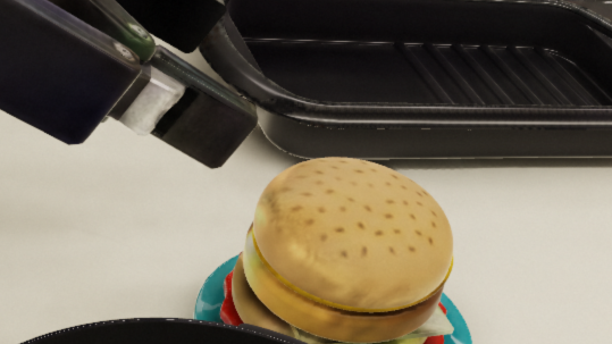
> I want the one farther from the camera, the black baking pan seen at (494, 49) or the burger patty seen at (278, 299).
the black baking pan
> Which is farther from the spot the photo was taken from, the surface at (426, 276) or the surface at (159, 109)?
the surface at (426, 276)
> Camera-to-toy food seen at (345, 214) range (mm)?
406 millimeters
